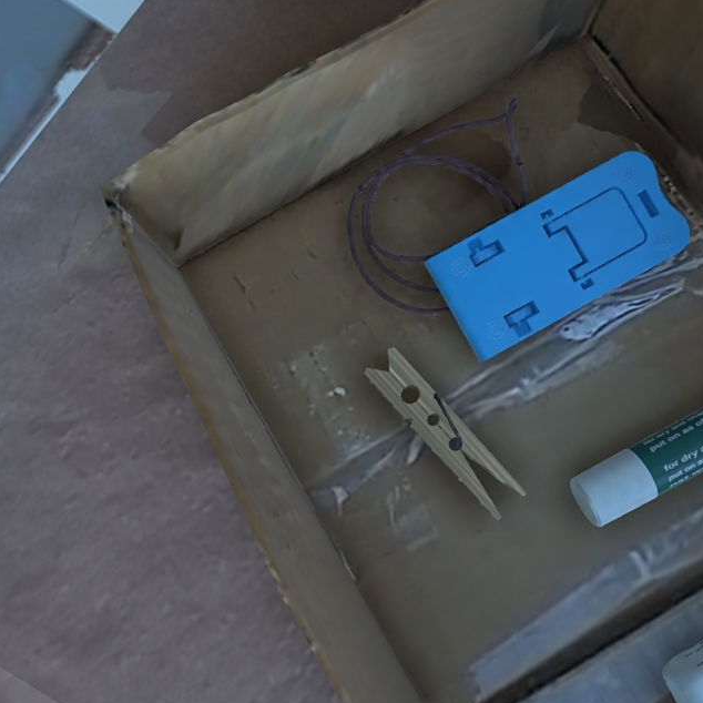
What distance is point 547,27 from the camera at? roughly 24.4 cm
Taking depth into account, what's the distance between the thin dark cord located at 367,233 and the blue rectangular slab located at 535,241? roughly 5.3 cm
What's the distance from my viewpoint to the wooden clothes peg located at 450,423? roughly 23.3 cm
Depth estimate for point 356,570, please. roughly 24.2 cm
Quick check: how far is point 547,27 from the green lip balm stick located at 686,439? roughly 13.4 cm
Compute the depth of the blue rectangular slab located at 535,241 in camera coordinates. roughly 24.2 cm
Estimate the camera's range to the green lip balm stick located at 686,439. roughly 22.5 cm
